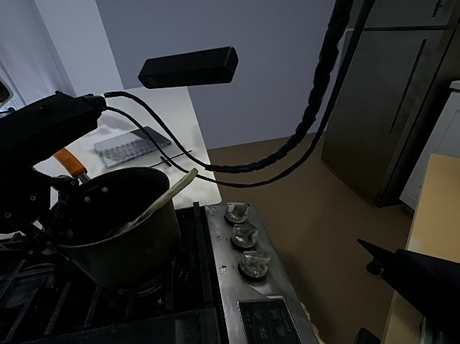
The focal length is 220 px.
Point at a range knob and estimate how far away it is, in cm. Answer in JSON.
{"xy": [257, 265], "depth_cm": 39.4}
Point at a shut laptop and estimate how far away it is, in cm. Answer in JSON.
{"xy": [127, 145], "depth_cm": 90.5}
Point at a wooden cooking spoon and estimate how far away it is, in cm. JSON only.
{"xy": [163, 198], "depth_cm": 28.1}
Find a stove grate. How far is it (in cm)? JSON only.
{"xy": [91, 325], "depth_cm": 32.9}
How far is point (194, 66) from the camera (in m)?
0.335
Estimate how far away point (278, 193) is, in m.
2.037
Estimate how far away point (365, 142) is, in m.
1.689
